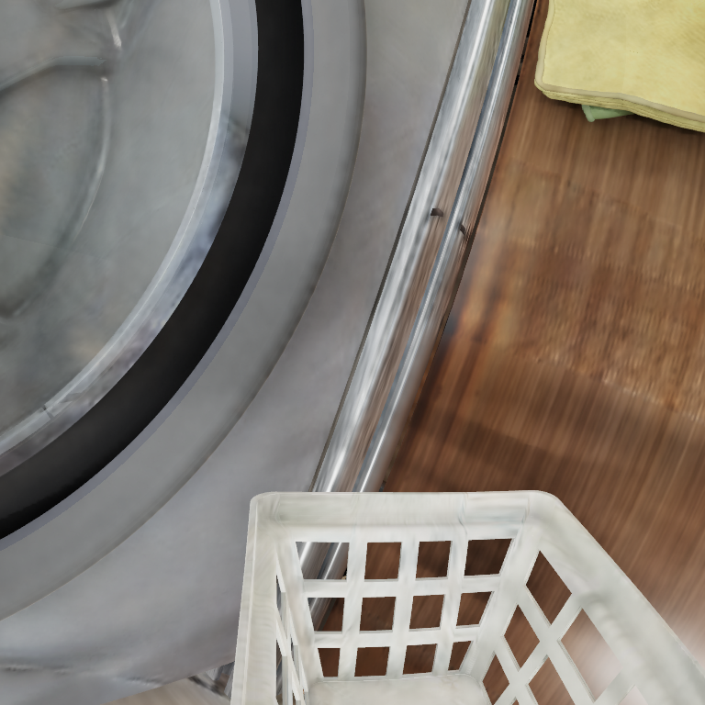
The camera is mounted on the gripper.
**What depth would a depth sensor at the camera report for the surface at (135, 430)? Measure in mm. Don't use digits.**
one hundred twenty-one millimetres

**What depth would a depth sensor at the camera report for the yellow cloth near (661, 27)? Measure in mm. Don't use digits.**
one hundred sixty millimetres

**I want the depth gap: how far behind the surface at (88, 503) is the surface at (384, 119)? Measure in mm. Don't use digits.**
sixty-eight millimetres

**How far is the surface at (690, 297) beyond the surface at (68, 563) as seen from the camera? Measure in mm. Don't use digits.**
seventy millimetres

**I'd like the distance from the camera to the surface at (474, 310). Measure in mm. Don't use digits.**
two hundred fourteen millimetres

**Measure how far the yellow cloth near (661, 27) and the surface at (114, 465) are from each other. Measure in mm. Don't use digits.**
two hundred fifty-three millimetres

